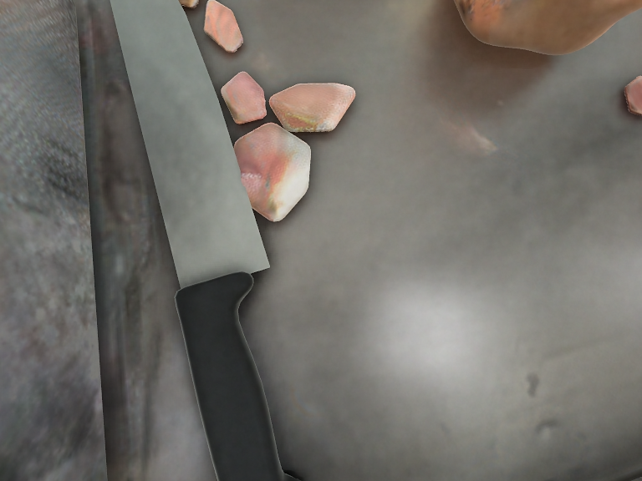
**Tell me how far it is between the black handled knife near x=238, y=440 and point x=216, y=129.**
About 0.160 m.

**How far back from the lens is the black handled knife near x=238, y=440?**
About 0.117 m.

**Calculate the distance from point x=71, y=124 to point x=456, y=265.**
About 0.229 m.

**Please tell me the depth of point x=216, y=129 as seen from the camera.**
About 0.155 m.

